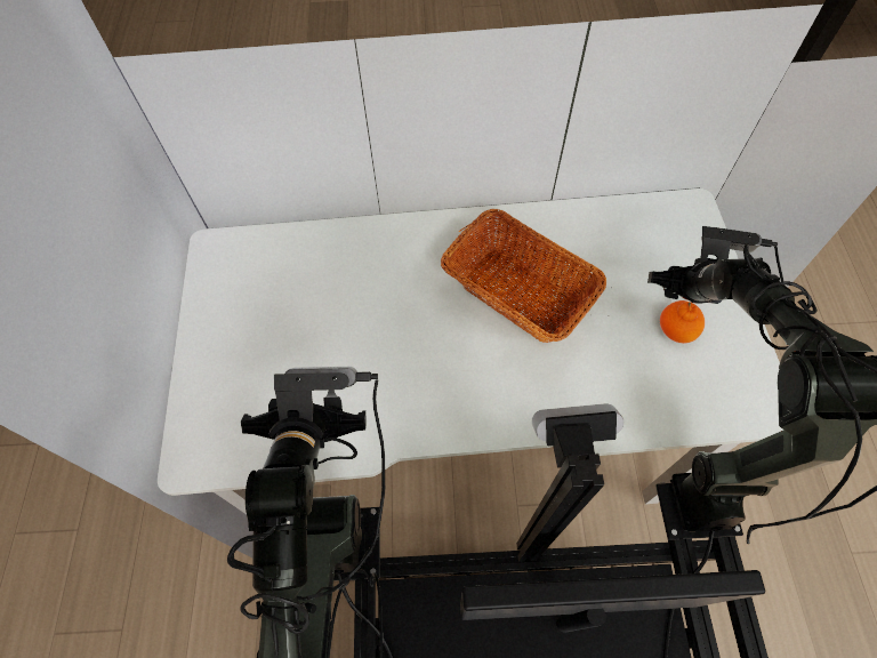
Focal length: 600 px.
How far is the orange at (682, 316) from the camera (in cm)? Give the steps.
Real size ≈ 8.5 cm
Opposite edges: (682, 300), (682, 343)
Size in the image = 343 − 300 = 43 px
Depth = focal length × real size / size in the image = 600 × 8.5 / 43 = 118.6 cm
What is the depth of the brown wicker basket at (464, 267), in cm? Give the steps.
Real size ≈ 31.1 cm
Opposite edges: (458, 230), (585, 315)
Size in the image = √((585 − 458)² + (315 − 230)²) = 153 px
Depth = focal length × real size / size in the image = 600 × 31.1 / 153 = 122.0 cm
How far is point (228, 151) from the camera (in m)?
1.181
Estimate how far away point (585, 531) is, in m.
1.756
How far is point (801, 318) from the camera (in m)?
0.708
